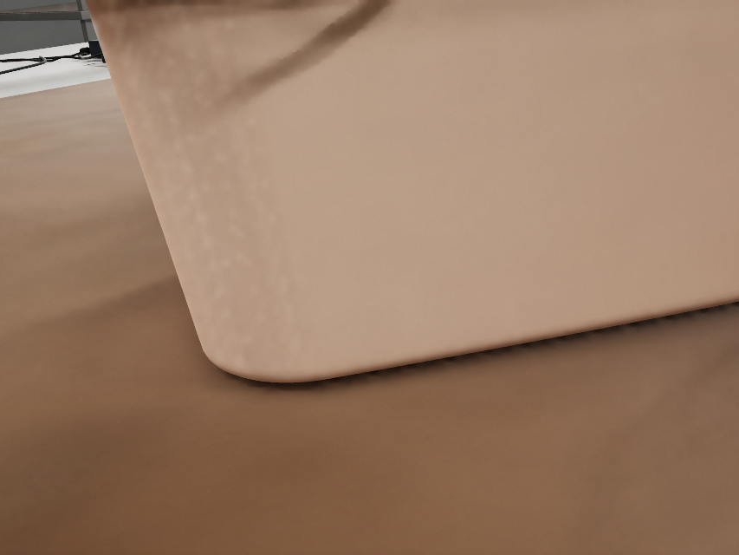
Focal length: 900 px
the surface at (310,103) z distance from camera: 26.7 cm.
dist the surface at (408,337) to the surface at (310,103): 8.9 cm.
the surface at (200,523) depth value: 24.3 cm.
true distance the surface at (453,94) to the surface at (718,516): 14.1 cm.
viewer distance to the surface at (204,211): 28.3 cm.
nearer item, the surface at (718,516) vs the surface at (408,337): The surface at (718,516).
